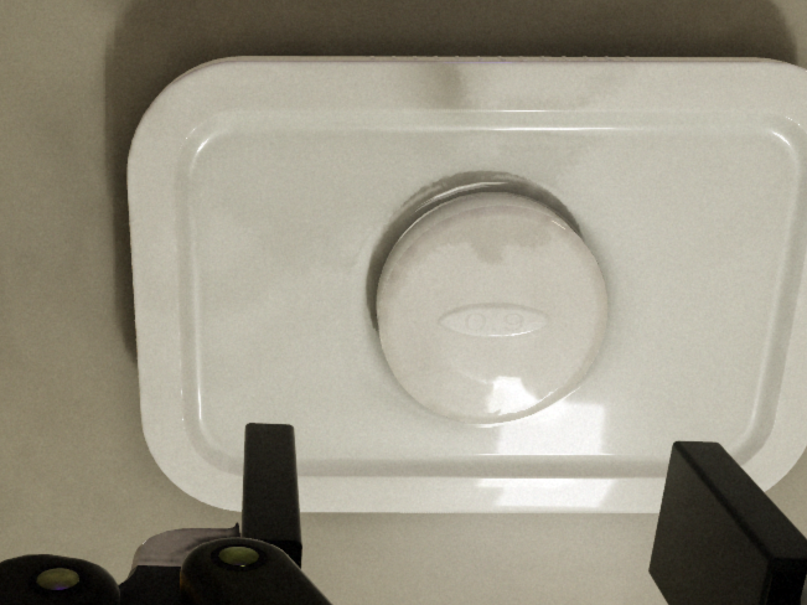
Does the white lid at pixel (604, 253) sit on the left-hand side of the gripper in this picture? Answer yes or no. No.
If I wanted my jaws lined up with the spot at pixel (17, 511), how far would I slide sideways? 4.0 inches left.
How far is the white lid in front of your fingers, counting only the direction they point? 3.9 inches.
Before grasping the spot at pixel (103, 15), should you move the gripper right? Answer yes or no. No.
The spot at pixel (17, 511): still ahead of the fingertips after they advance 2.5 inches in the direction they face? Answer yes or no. Yes.
